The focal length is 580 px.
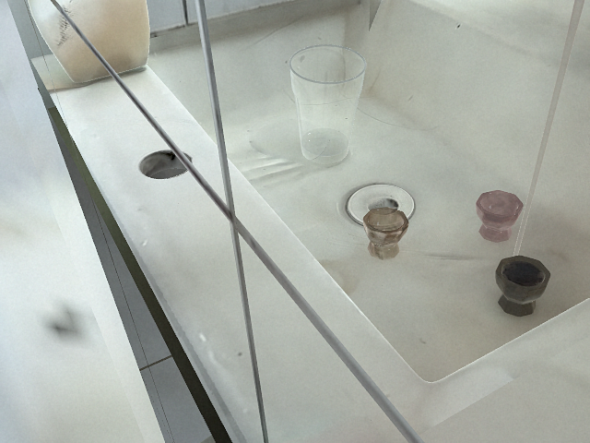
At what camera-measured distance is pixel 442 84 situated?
0.59 meters

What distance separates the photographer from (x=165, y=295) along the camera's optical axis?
0.28 meters

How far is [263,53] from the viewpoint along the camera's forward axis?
2.090ft

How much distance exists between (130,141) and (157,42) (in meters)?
0.22

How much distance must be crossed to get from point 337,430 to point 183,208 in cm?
16.9

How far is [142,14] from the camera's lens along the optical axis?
0.46 meters

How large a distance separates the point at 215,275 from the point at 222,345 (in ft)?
0.17

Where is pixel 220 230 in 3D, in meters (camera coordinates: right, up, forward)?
(-0.043, -0.005, 0.334)

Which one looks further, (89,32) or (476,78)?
(476,78)

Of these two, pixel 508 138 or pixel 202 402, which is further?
pixel 508 138

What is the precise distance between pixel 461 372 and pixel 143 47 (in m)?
0.36

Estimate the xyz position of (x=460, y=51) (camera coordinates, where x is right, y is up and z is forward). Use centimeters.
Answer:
(16.4, 16.8, 57.7)

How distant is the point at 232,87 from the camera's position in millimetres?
630

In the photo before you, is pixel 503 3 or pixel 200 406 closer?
pixel 200 406

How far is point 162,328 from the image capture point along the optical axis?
333 mm

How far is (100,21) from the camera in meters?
0.45

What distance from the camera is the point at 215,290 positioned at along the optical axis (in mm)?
297

